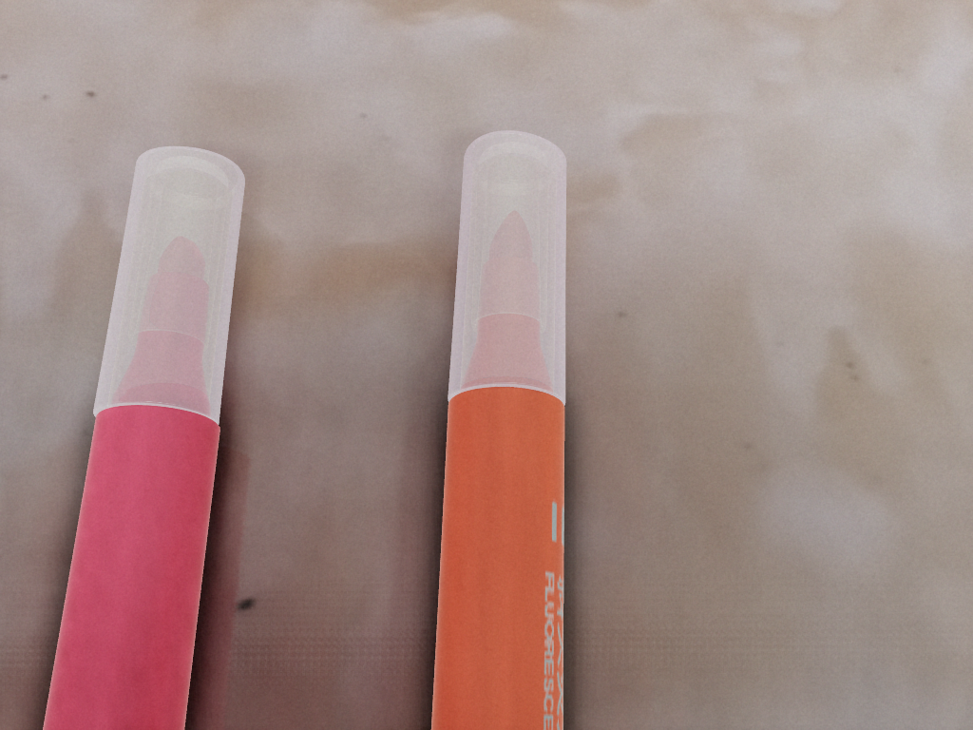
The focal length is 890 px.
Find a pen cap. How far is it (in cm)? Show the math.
Position in the image: (183, 255)
Endpoints: (117, 279), (232, 291)
Span in pixels = √((232 - 117)² + (291 - 279)²) = 116 px
Physical span ≈ 1.4 cm
Distance from the camera = focal length · physical span / span in pixels = 890 · 1.4 / 116 = 10.7 cm
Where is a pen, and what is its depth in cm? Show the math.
Position in the image: (111, 624)
Endpoints: (71, 564), (202, 579)
Span in pixels = √((202 - 71)² + (579 - 564)²) = 132 px
Physical span ≈ 1.4 cm
Distance from the camera = focal length · physical span / span in pixels = 890 · 1.4 / 132 = 9.4 cm
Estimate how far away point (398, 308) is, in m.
0.127
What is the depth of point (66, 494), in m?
0.118
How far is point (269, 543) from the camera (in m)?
0.116
